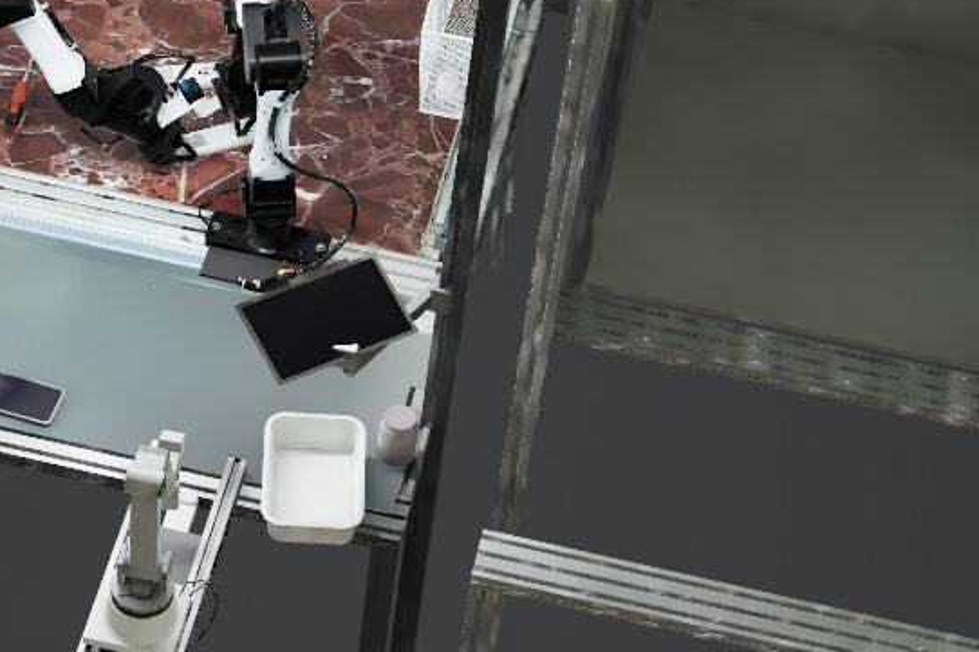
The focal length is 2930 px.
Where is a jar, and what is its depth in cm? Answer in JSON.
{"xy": [401, 450], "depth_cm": 446.3}
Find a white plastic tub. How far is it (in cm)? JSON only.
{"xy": [302, 452], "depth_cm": 450.3}
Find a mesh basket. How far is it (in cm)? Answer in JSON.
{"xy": [441, 13], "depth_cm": 478.6}
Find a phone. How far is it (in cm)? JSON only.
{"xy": [11, 387], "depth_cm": 454.7}
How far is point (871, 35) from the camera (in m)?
5.17
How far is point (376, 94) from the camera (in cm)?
501.4
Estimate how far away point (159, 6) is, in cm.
512.6
